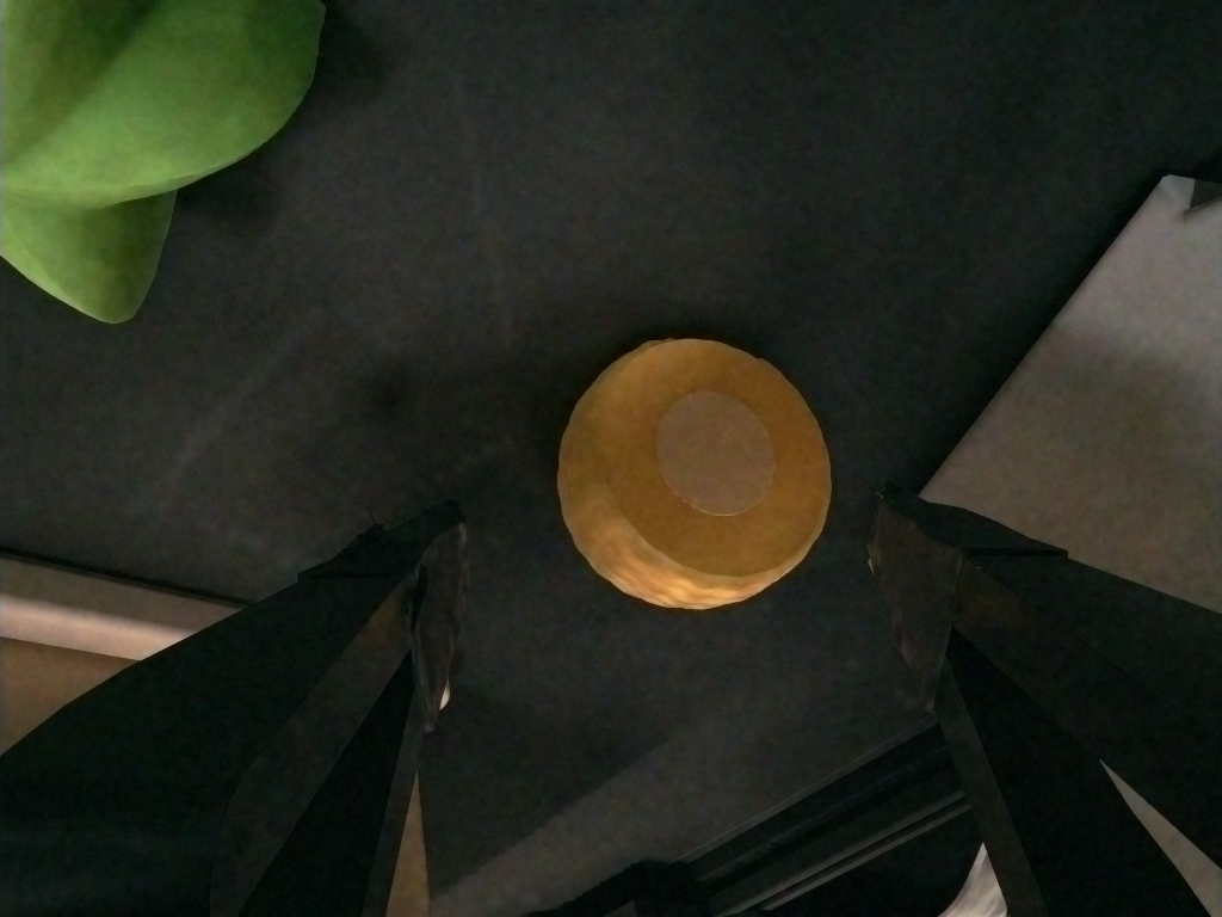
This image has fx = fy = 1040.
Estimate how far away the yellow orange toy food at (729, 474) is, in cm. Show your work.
True span: about 3.8 cm
Edges: (558, 468), (830, 479)
Apparent span = sqrt((830 - 558)^2 + (479 - 468)^2) = 272 px
Depth = focal length * true span / apparent span = 1040 * 3.8 / 272 = 14.5 cm
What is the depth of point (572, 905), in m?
0.354
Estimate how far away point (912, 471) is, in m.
0.198
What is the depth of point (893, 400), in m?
0.180
